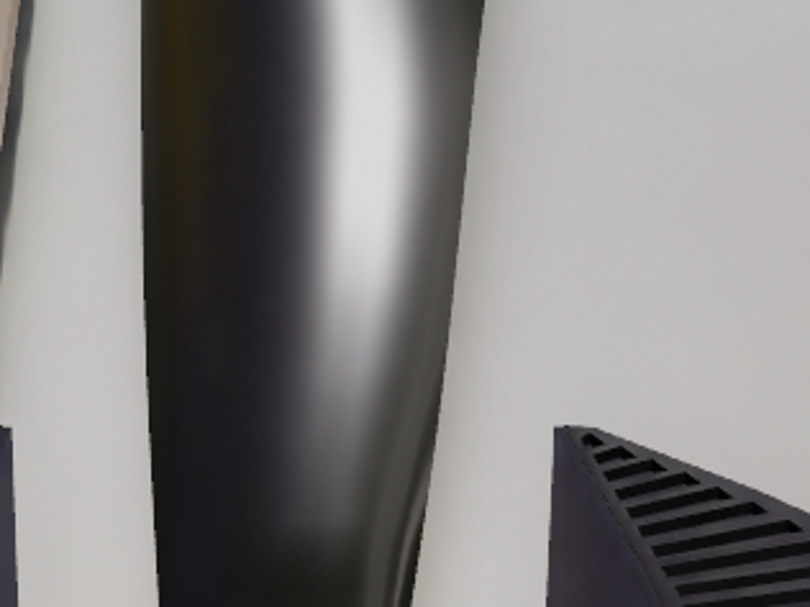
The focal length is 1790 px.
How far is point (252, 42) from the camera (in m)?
0.27
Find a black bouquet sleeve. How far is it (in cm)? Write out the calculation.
Position in the image: (326, 418)
Edges: (144, 298), (453, 298)
Span in the image = 453 − 144 = 309 px
Physical span ≈ 4.7 cm
Depth = focal length × physical span / span in the image = 1790 × 4.7 / 309 = 27.2 cm
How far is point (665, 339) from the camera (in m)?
0.27
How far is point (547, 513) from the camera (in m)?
0.26
